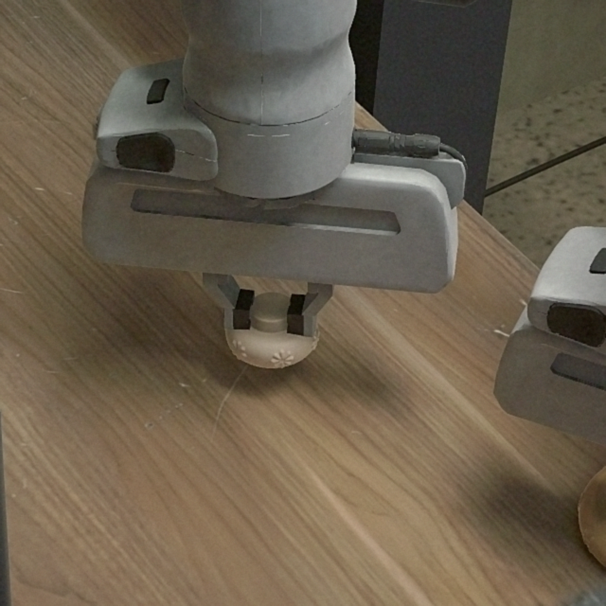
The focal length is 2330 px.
Question: Estimate the camera's range to point 254,571.
Answer: Roughly 1.20 meters

Question: What distance is point 60,301 from the camera at?
Answer: Roughly 1.35 meters

Question: I'd like to know the distance between point 105,487 and point 136,593.
Answer: Roughly 0.08 meters

